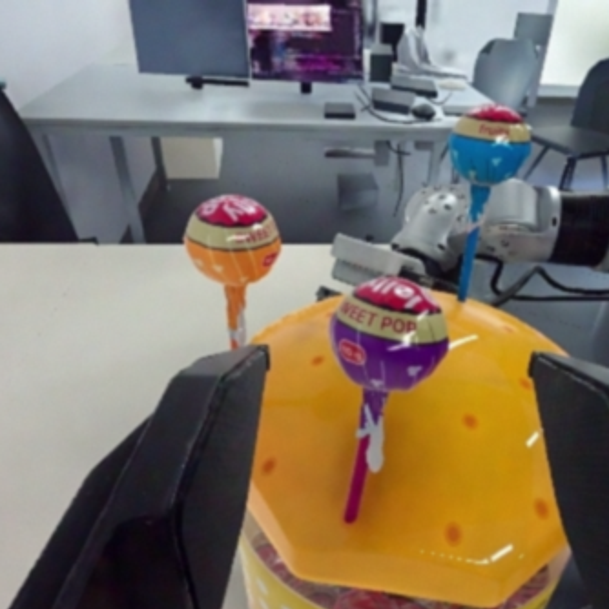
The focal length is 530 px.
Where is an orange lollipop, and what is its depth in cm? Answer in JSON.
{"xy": [250, 241], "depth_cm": 14.1}
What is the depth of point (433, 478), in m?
0.152
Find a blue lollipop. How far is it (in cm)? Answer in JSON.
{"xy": [495, 143], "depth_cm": 16.1}
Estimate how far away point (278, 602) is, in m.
0.190
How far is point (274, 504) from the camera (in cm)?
15.7
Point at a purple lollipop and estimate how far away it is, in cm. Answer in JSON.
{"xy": [396, 316], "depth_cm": 10.5}
